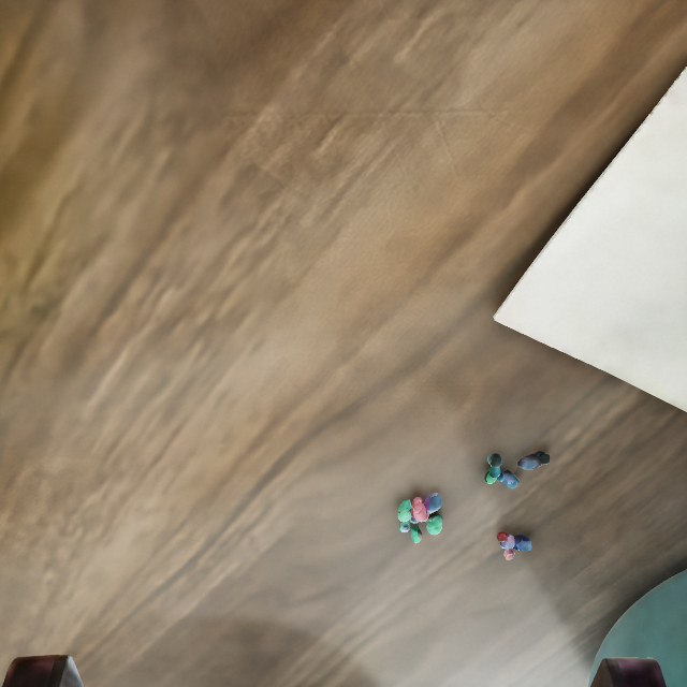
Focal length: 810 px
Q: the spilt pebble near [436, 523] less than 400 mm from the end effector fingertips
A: Yes
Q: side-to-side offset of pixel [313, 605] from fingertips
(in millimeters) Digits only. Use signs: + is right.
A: -10
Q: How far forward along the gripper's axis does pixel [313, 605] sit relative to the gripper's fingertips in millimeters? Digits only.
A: 111
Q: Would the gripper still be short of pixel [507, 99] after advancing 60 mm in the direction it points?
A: Yes
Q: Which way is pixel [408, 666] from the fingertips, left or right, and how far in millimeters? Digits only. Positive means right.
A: +28
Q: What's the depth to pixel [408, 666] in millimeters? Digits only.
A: 327
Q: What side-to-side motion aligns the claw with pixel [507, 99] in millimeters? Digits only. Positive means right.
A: +44
